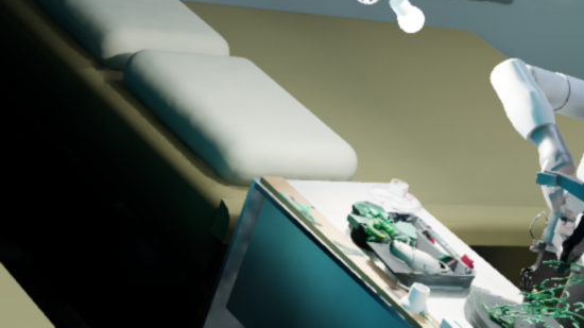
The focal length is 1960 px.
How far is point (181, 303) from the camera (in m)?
4.834
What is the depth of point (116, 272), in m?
5.060
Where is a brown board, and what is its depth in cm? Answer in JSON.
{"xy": [368, 271], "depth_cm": 433.5}
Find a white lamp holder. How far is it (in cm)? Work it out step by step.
Location: (381, 192)
Opposite edges: (376, 184), (421, 206)
Apparent span = √((421 − 376)² + (206 − 184)²) = 50 px
Actual span ≈ 12.5 cm
Depth = focal length × actual span / apparent span = 1960 × 12.5 / 50 = 490.0 cm
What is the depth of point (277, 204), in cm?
455.8
